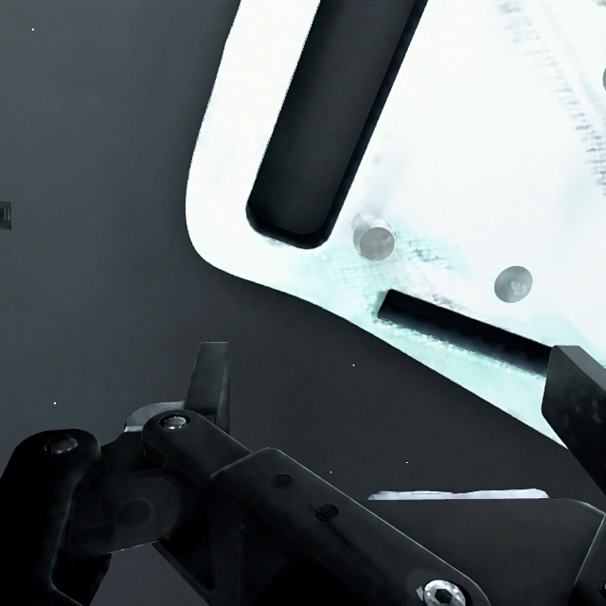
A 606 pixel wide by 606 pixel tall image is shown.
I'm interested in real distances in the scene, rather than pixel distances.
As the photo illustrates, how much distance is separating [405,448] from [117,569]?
13.4 centimetres

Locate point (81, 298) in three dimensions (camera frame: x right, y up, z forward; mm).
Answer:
(-78, 2, 212)

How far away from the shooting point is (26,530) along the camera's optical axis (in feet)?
0.275

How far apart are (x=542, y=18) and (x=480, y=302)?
8.6 cm

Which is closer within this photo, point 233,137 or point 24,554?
point 24,554

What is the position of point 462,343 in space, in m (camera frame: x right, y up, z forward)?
(0.056, -0.014, 0.209)

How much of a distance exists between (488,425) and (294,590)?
180 millimetres

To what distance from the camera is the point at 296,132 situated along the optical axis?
19.6cm

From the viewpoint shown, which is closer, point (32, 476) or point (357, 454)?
point (32, 476)

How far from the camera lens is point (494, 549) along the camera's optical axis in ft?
0.282

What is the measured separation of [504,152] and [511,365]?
0.074m

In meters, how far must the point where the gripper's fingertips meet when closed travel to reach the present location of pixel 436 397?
0.073

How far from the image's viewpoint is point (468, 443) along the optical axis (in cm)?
24.4

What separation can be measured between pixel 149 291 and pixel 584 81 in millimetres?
155

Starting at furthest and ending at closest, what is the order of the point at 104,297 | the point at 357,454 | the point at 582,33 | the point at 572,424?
1. the point at 357,454
2. the point at 104,297
3. the point at 582,33
4. the point at 572,424

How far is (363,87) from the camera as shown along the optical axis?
19.3 cm

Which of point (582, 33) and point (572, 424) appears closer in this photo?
point (572, 424)

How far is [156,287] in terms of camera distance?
0.212 m

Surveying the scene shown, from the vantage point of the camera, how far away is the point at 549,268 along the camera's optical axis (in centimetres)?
19.7

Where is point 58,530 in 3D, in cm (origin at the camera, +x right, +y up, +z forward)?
(-3.5, -3.2, 8.5)

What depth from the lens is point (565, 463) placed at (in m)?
0.250

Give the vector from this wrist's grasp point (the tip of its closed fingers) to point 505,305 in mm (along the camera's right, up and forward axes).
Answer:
(46, 14, 28)

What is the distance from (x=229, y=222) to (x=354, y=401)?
9.0 centimetres

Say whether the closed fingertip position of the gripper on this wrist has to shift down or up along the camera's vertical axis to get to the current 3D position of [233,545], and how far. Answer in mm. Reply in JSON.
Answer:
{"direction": "down", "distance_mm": 23}

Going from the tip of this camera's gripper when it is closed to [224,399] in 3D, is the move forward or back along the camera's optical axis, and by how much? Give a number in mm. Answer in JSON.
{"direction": "back", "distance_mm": 35}

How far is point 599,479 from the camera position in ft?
0.445

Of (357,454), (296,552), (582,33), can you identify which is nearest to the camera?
(296,552)
